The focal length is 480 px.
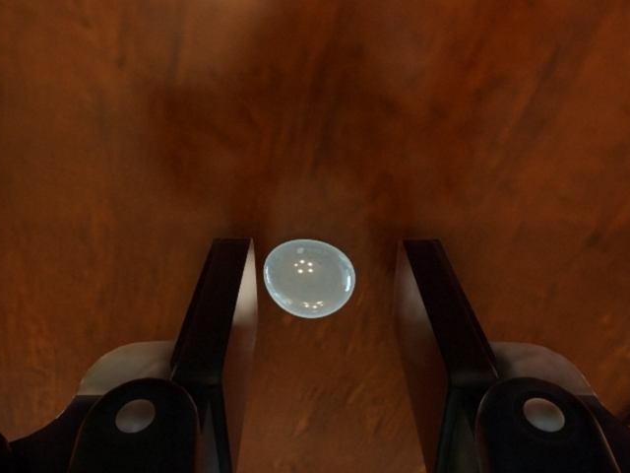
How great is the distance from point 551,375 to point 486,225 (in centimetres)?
4.3

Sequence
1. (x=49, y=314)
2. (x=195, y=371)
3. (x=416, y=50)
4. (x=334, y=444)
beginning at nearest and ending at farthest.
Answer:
(x=195, y=371)
(x=416, y=50)
(x=49, y=314)
(x=334, y=444)

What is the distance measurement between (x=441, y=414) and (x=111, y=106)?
0.248 ft

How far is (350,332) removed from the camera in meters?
0.114

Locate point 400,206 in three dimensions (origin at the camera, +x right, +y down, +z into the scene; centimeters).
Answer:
(1.7, -0.6, 9.8)

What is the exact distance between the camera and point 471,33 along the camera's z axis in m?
0.083

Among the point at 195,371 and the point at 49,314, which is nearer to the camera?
the point at 195,371

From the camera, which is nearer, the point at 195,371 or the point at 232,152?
the point at 195,371

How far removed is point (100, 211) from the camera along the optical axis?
0.098 meters

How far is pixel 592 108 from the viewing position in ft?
0.293

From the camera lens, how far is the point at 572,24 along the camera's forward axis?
0.270 ft

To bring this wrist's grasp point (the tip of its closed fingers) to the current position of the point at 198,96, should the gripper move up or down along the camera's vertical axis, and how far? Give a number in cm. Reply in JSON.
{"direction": "up", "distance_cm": 3.4}

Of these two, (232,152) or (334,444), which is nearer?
(232,152)

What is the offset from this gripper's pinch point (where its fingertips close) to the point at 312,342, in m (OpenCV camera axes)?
(-0.003, 0.017, 0.019)

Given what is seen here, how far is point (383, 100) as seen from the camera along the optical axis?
3.46 inches

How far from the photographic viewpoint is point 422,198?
98mm

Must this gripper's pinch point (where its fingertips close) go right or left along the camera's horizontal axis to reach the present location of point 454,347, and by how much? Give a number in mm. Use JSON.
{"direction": "right", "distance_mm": 16}

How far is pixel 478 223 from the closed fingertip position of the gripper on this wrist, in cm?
3.4

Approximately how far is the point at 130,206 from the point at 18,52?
3.3cm

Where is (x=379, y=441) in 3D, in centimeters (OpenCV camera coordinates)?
(1.8, 5.7, 13.4)

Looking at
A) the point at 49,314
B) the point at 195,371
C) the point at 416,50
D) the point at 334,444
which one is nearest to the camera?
the point at 195,371

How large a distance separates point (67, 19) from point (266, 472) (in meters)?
0.124

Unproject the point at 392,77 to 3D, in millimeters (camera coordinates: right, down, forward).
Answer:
(14, -28, 86)

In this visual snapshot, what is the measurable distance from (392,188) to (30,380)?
0.102m

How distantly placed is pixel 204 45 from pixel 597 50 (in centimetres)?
6.8

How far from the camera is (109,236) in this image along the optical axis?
10.1 cm

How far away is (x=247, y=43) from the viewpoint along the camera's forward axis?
0.083m
